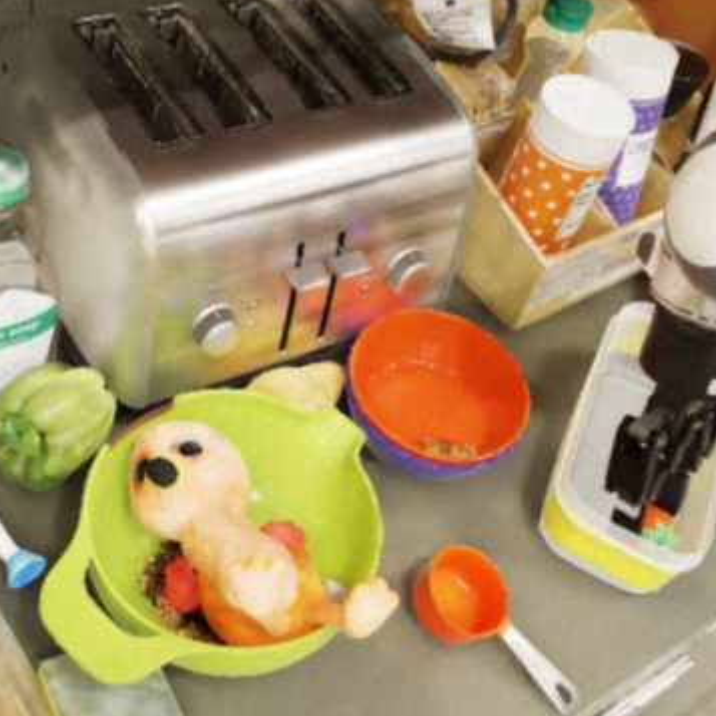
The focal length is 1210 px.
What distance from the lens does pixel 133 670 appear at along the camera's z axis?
26.78 inches

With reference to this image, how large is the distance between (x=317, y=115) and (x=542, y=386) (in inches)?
12.53

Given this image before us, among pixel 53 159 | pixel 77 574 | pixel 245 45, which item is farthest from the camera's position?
pixel 245 45

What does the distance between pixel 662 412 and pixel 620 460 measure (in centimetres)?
4.4

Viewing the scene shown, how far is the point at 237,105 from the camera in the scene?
844 mm

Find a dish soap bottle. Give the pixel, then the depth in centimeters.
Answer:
[1, 313], 76.8 centimeters

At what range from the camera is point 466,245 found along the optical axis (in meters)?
1.051

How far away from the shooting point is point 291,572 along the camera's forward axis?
74.3 cm

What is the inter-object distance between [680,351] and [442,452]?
0.201 metres

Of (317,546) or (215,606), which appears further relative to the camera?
(317,546)

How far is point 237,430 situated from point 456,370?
0.716 feet

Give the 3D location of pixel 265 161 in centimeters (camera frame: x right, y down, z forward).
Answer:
(-6.1, -13.1, 80.2)

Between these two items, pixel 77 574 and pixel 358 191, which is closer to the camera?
pixel 77 574

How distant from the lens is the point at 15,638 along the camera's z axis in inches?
29.87

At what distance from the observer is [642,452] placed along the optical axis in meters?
0.833

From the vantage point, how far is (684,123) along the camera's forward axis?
1188 millimetres

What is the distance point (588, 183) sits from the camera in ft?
3.219

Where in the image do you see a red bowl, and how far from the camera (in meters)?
(446, 368), 0.982 meters

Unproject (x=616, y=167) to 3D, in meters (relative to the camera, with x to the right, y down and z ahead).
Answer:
(0.221, -0.164, 1.049)
